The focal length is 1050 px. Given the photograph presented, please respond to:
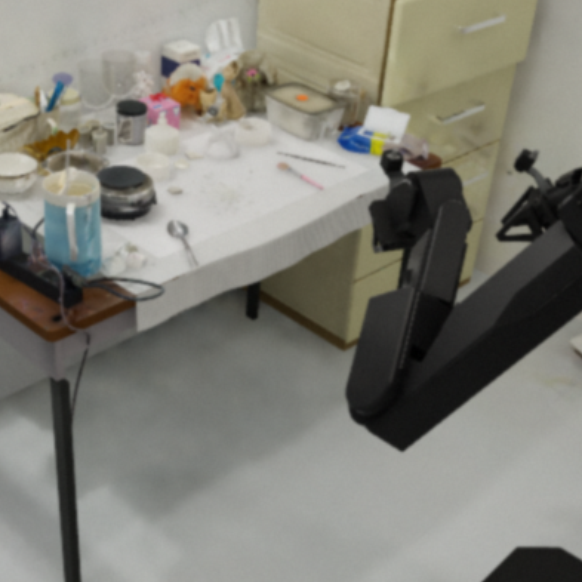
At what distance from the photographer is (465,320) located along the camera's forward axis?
1.220 meters

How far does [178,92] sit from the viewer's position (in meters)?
2.492

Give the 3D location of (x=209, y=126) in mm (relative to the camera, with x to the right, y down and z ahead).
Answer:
(-196, -394, 2535)

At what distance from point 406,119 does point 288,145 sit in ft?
0.955

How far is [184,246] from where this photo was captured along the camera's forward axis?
6.714 ft

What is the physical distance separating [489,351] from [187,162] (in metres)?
1.281

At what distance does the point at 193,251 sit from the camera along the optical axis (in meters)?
2.035

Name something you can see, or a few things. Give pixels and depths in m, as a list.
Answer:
- blue water jug (79, 248): 1.883 m
- storage box (305, 99): 2.513 m
- small electric hot plate (132, 197): 2.072 m

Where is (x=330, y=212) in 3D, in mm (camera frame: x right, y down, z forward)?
(83, -164, 2220)

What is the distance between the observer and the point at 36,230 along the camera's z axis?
2008 millimetres

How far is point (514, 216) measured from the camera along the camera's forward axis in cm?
173.2

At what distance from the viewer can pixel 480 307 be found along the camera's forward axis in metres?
1.213

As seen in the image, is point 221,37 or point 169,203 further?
point 221,37

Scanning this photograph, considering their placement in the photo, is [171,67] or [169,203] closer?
[169,203]

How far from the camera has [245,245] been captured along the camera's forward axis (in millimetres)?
2070

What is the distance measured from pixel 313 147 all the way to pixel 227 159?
22.2cm

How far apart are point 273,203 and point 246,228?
127 mm

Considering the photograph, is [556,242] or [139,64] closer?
[556,242]
